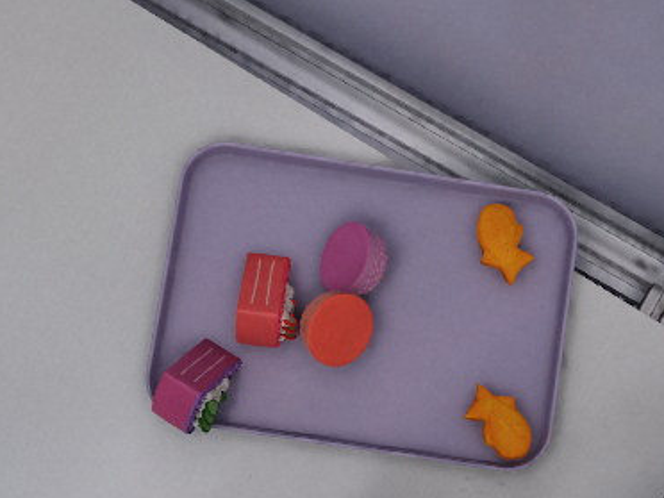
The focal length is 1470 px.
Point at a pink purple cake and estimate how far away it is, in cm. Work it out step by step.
Position in the image: (363, 257)
Opposite edges: (348, 292), (360, 223)
Size in the image = √((360 - 348)² + (292 - 223)²) = 70 px
Actual size ≈ 5.4 cm
Depth = focal length × actual size / size in the image = 1470 × 5.4 / 70 = 113.4 cm
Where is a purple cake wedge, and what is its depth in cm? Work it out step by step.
Position in the image: (182, 409)
Opposite edges: (173, 426), (216, 344)
Size in the image = √((216 - 173)² + (426 - 344)²) = 93 px
Actual size ≈ 7.4 cm
Depth = focal length × actual size / size in the image = 1470 × 7.4 / 93 = 117.0 cm
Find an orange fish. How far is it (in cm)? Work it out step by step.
Position in the image: (498, 409)
Opposite edges: (467, 410), (531, 437)
Size in the image = √((531 - 467)² + (437 - 410)²) = 69 px
Actual size ≈ 5.3 cm
Depth = focal length × actual size / size in the image = 1470 × 5.3 / 69 = 112.9 cm
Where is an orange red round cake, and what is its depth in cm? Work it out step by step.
Position in the image: (348, 323)
Opposite edges: (310, 353), (363, 300)
Size in the image = √((363 - 310)² + (353 - 300)²) = 75 px
Actual size ≈ 5.8 cm
Depth = focal length × actual size / size in the image = 1470 × 5.8 / 75 = 113.7 cm
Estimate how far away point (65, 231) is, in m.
1.135
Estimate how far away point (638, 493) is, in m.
1.142
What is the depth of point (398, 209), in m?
1.155
